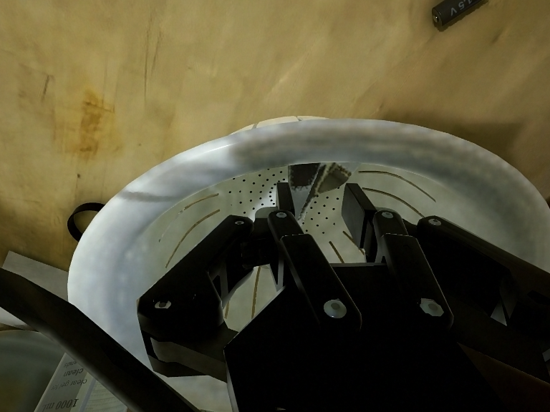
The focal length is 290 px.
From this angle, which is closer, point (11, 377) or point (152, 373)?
point (152, 373)

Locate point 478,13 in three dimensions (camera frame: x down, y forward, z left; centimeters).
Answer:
(-14.0, 21.6, -14.8)

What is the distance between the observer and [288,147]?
10.0 centimetres

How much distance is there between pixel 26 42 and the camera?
212mm

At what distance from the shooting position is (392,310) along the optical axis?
8.4cm

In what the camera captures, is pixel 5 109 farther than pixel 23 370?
No

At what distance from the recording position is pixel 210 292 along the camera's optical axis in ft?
0.281

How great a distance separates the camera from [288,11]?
0.209 metres

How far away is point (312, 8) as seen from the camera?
0.209 meters

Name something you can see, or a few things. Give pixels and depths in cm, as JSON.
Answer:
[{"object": "black band", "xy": [70, 227], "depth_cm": 30.4}]

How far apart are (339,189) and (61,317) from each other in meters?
0.267

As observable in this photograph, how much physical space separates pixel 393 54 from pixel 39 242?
40.8 centimetres

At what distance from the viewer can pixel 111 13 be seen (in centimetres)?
20.4

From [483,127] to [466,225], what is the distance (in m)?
0.150

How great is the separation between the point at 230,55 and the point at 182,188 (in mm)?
158

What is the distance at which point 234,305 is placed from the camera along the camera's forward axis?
290 millimetres

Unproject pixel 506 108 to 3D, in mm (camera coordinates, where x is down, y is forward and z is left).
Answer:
(-86, 260, -203)

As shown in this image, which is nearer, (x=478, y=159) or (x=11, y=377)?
(x=478, y=159)
